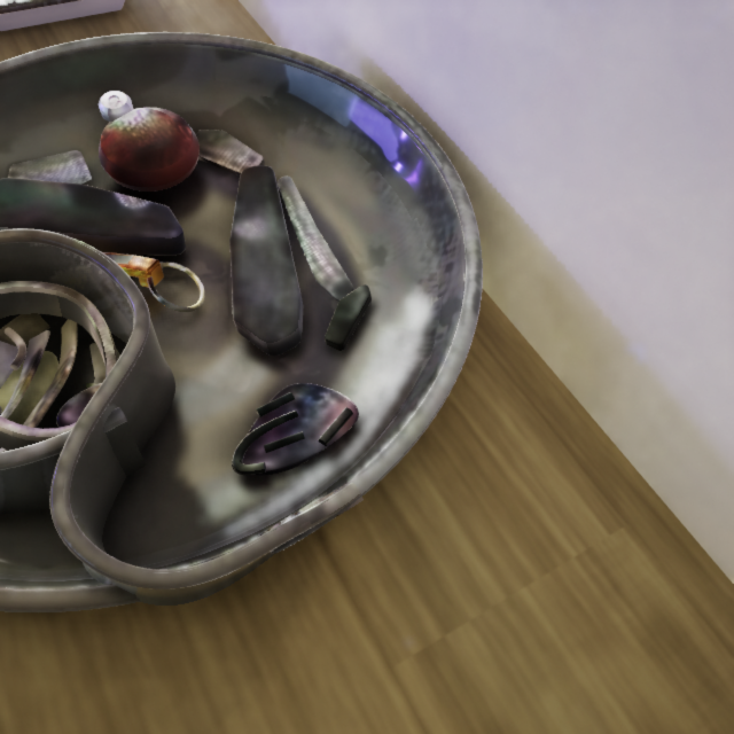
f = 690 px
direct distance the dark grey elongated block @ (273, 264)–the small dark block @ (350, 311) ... 0.040 m
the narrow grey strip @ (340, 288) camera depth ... 0.305 m
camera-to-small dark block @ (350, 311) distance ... 0.292 m
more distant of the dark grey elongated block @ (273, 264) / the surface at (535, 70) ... The dark grey elongated block @ (273, 264)
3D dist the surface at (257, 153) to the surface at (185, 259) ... 0.068 m
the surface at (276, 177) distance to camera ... 0.344 m
